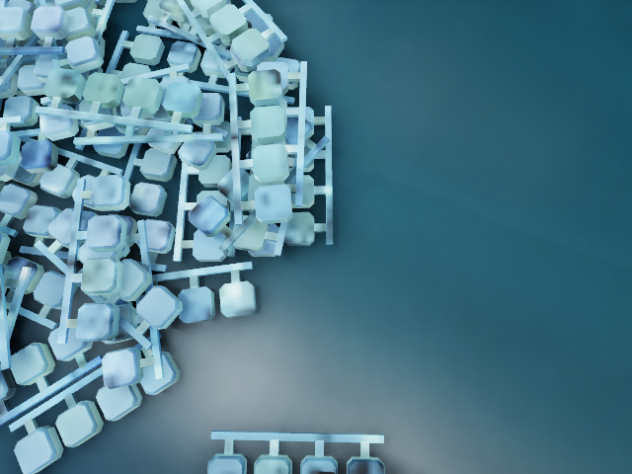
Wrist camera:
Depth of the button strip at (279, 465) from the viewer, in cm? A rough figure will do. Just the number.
12

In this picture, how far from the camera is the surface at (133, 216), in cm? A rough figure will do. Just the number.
15

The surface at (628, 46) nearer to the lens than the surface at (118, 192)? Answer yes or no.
No

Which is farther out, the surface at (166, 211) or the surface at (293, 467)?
surface at (166, 211)

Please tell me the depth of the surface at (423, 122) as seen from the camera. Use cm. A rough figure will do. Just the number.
15

